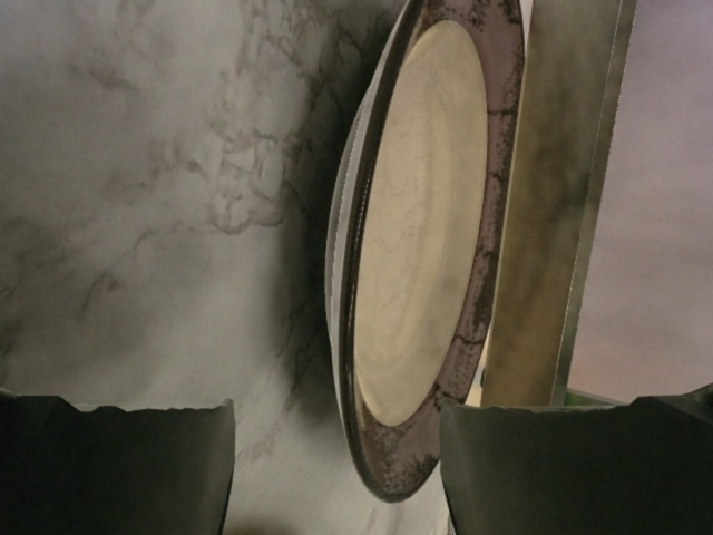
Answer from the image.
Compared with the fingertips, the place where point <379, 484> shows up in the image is lower.
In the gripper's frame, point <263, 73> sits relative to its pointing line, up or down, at 0.05 m up.
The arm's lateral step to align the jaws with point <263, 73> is 0.02 m to the left.
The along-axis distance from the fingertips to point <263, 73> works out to 0.07 m.
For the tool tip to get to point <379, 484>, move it 0.02 m to the right, 0.08 m down and 0.04 m forward.
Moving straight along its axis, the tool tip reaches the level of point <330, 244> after 0.07 m.
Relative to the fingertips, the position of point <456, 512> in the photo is lower.
